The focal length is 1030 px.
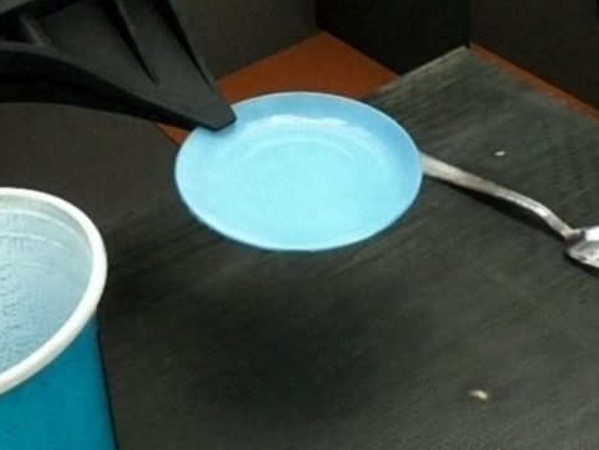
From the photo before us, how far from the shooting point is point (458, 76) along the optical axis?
601 mm

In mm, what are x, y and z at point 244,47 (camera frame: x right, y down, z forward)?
(-114, -365, 2114)

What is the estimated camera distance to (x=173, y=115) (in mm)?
426

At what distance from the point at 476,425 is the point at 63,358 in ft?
0.585

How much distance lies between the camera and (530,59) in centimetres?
197.0

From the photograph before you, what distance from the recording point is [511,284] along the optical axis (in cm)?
46.7

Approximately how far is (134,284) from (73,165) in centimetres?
141.0

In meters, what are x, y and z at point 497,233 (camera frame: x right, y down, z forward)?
(0.096, 0.004, 0.495)

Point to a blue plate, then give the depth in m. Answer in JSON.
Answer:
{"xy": [268, 171], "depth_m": 0.423}

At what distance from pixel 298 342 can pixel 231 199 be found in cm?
8.1

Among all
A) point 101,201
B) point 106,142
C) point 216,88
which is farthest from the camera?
point 106,142

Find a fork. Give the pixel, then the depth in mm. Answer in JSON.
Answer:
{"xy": [578, 244], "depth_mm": 479}

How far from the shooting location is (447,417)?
41.5cm

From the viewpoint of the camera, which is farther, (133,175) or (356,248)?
(133,175)

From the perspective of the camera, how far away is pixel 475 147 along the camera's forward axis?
1.796 ft

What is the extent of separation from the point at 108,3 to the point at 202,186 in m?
0.085

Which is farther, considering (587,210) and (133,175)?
(133,175)

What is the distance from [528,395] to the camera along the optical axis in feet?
1.375

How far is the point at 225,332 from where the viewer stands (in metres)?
0.464
